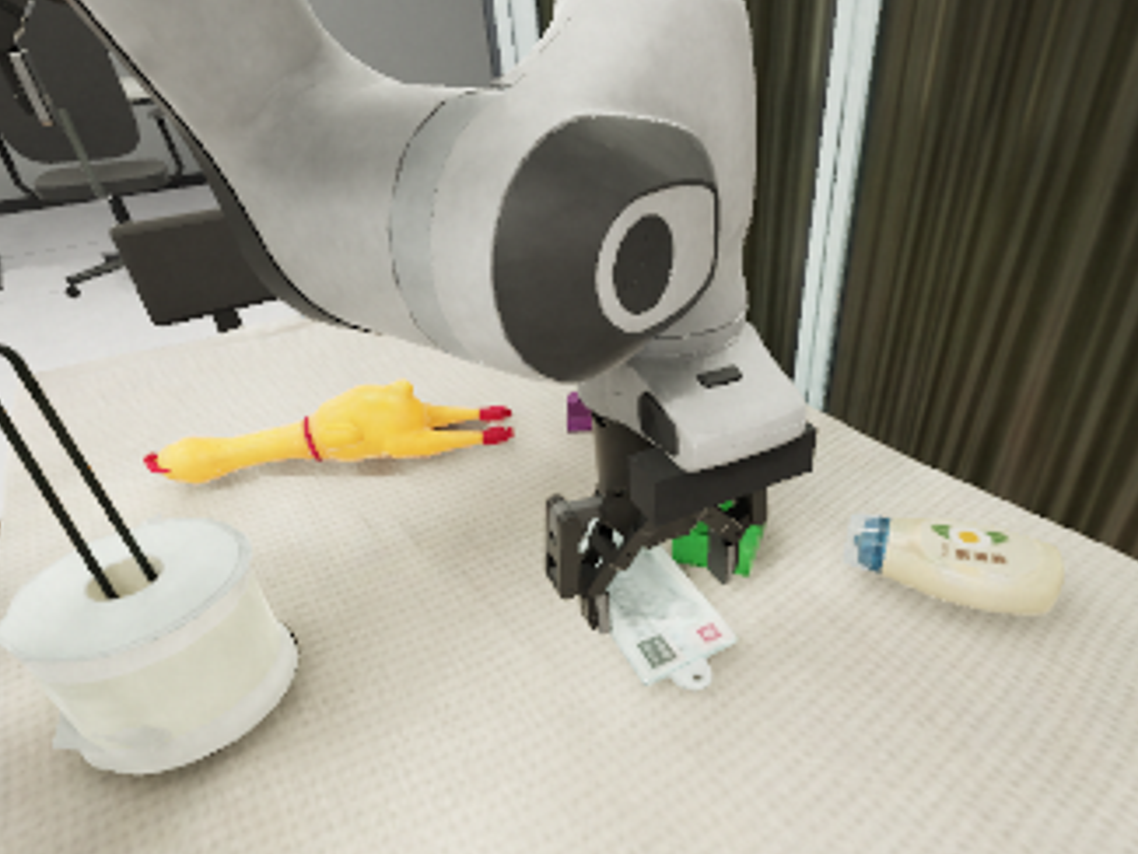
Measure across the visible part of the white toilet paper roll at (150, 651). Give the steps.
True span ≈ 15.2 cm
Opposite edges: (100, 539), (198, 759)
Span in pixels = sqrt((198 - 100)^2 + (759 - 539)^2) = 241 px
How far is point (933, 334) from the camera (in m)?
0.900
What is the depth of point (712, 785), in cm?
40.4
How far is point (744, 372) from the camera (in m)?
0.316
